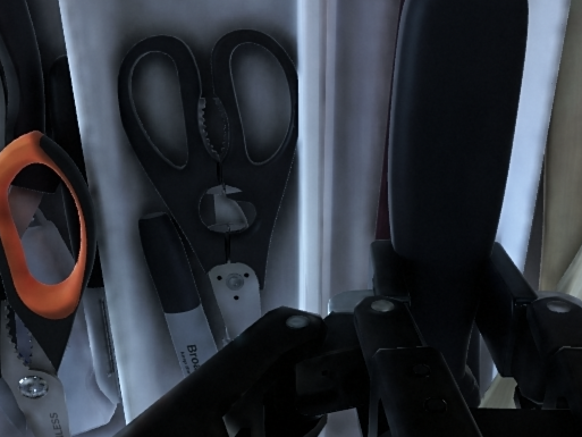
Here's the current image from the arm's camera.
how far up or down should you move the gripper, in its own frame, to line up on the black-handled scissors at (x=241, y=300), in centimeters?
down 7.2 cm

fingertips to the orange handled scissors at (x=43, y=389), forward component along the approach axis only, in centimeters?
7.8 cm

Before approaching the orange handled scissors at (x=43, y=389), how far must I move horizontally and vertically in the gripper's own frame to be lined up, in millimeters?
left 168 mm, down 103 mm

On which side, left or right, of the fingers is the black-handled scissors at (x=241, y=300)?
left

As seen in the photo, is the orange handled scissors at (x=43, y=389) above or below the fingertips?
below

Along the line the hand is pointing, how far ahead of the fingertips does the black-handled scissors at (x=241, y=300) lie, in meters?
0.114 m

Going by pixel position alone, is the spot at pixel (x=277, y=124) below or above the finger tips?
above

